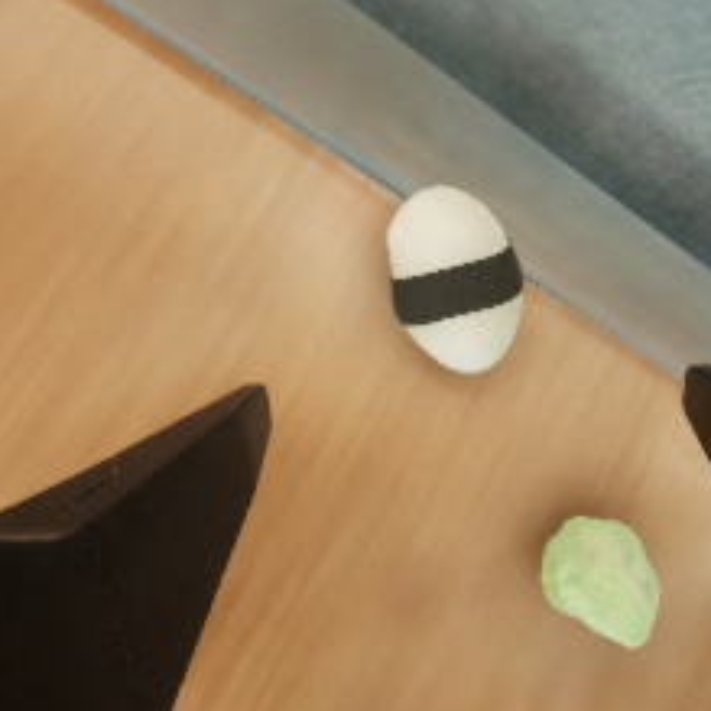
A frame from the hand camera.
- Could you work out the distance between the point at 657,8 and the white toy sushi seen at 443,271? (in millimetres) Number only.
= 94
- What depth does the camera see the point at 105,144 at? (in millimetres) Number only.
= 149
- In three-dimensional space, how far apart are the point at 154,300 and the point at 241,693? (in millimetres) Number only.
= 118
- Checking: how far is the point at 89,112 from my camera right now? (in millimetres) Number only.
= 148
- Give the depth of the white toy sushi seen at 443,271 relative to the camera. (in millimetres) Number only.
= 131
- Need the camera-distance difference: the point at 241,693 minus the point at 657,8. (in millimetres) Number only.
= 56
- What's the distance from my viewpoint to the point at 154,300? (in millimetres) Number only.
= 157
